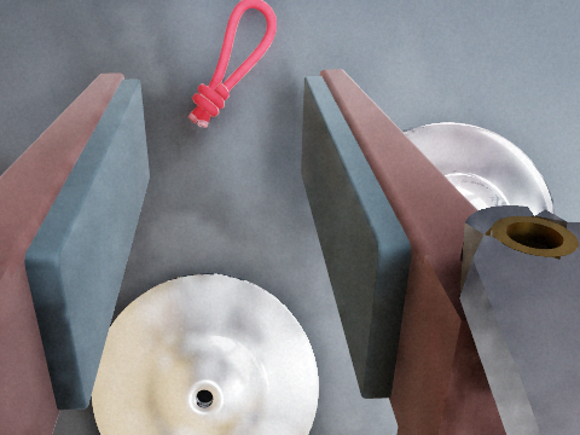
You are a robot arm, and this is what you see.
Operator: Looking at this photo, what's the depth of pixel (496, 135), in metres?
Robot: 0.146 metres
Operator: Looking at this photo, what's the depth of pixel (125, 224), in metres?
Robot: 0.085 metres
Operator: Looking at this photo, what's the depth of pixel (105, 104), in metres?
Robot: 0.089 metres
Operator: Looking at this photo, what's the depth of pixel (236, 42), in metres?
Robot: 0.143 metres
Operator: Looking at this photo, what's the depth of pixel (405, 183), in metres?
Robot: 0.065 metres
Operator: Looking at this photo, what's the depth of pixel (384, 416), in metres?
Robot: 0.146 metres
